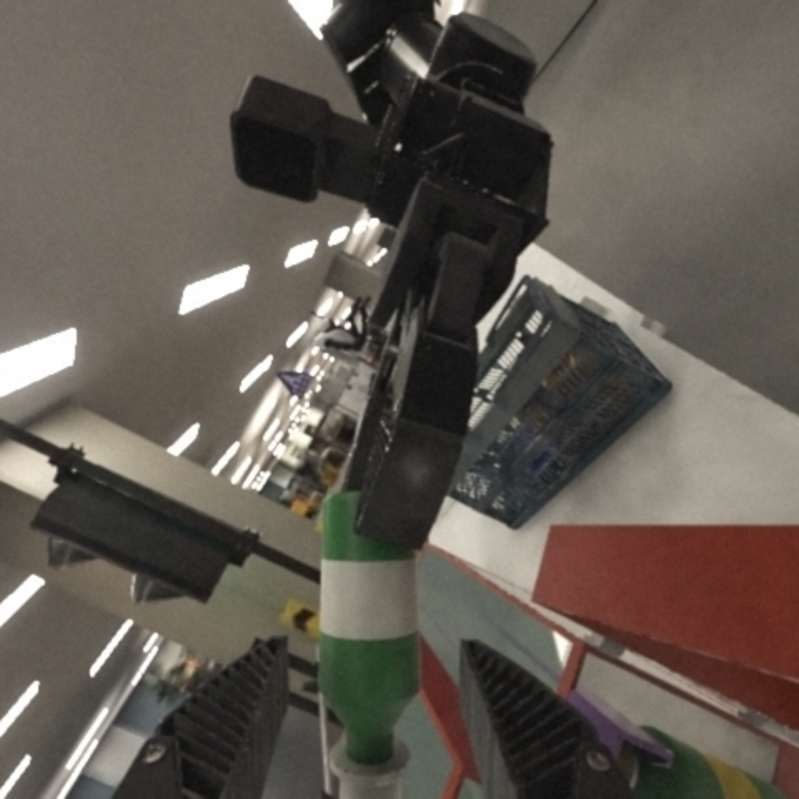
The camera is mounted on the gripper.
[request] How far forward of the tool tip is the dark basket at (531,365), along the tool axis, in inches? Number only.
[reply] 13.5
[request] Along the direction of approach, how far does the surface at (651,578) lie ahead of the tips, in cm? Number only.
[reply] 0.6
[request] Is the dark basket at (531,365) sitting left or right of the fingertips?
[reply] right
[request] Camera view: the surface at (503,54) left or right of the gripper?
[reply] right
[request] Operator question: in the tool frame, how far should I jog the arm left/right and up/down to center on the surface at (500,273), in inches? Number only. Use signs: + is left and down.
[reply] [-2.3, -5.8]
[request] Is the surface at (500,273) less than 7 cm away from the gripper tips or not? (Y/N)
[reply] N.
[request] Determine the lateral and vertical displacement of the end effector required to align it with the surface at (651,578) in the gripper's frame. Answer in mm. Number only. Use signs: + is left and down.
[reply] [-104, -28]
